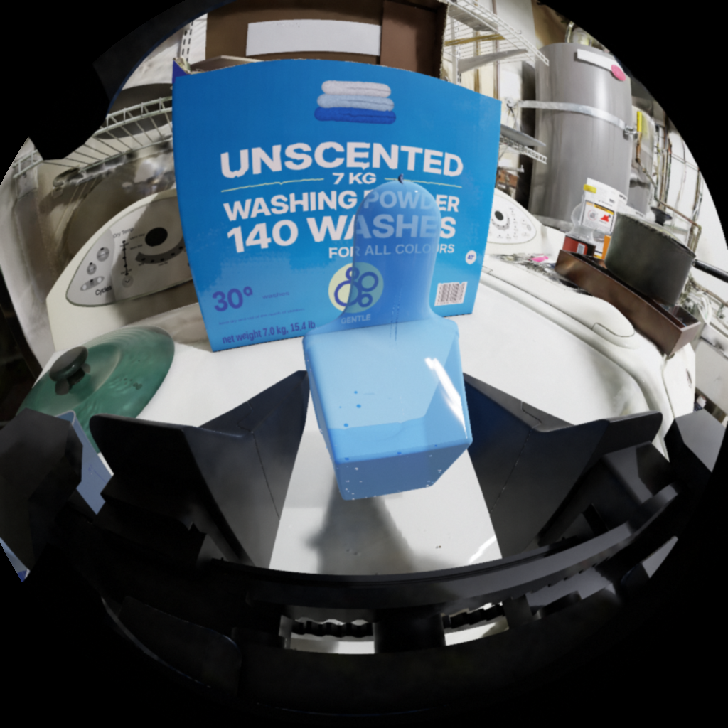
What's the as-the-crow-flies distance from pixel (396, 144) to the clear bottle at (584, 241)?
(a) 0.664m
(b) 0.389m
(a) 0.664m
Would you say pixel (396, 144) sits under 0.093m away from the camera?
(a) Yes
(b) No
(b) No
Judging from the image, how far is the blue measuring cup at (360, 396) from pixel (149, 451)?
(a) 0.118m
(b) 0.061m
(b) 0.061m
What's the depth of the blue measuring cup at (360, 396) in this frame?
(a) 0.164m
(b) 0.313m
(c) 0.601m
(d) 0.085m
(d) 0.085m
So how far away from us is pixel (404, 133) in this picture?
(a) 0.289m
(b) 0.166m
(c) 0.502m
(b) 0.166m
